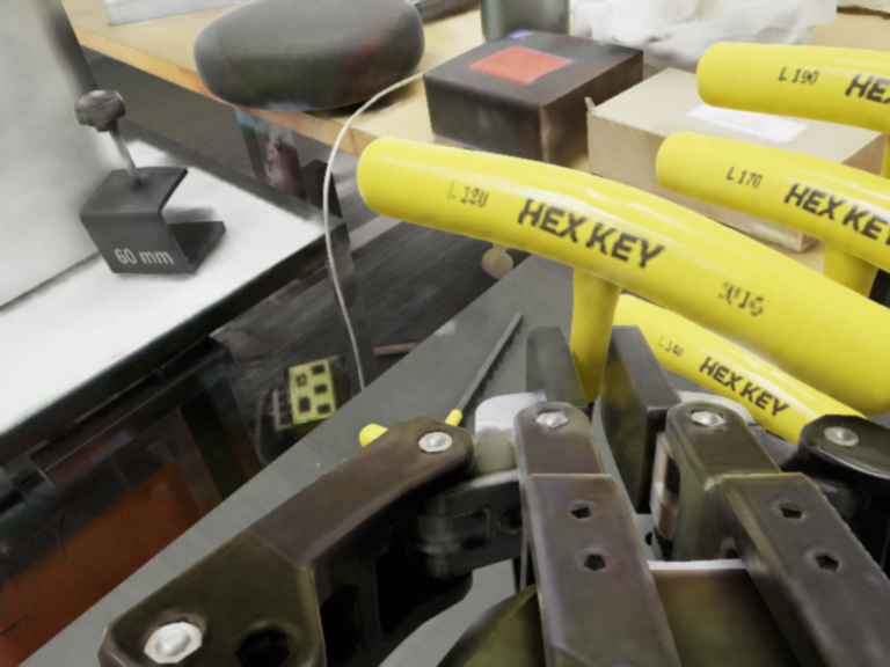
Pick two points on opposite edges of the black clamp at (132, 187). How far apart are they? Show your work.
True size ≈ 8.6 cm
Endpoints: (82, 223), (164, 166)
Size in pixels = sqrt((164 - 82)^2 + (223 - 166)^2) = 100 px
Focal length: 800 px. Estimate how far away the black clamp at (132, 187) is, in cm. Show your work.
Depth = focal length * true size / size in pixels = 800 * 8.6 / 100 = 68.8 cm
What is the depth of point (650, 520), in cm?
31.3
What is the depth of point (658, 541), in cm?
13.0
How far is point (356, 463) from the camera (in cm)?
11.2
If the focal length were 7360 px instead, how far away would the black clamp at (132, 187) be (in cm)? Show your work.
Depth = focal length * true size / size in pixels = 7360 * 8.6 / 100 = 633.0 cm
